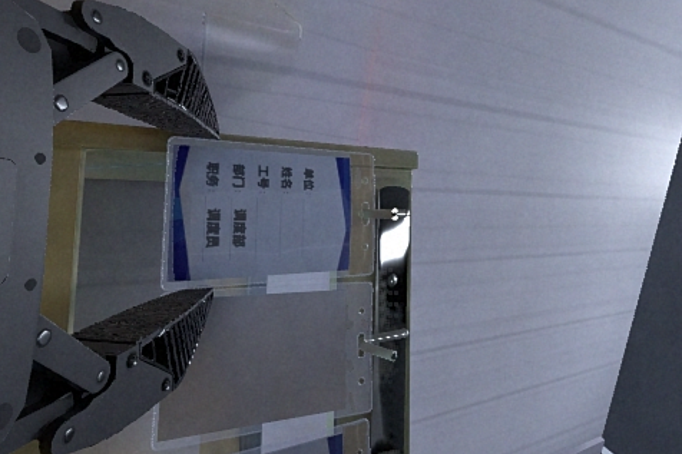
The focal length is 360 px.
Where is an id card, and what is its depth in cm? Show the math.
Location: (284, 354)
Edges: (257, 286), (264, 430)
Apparent span = sqrt((264 - 257)**2 + (430 - 286)**2) = 144 px
Physical span ~ 7.5 cm
Distance = focal length * physical span / apparent span = 360 * 7.5 / 144 = 18.8 cm
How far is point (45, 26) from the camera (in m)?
0.090
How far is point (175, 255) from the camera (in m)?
0.175
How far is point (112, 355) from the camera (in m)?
0.109
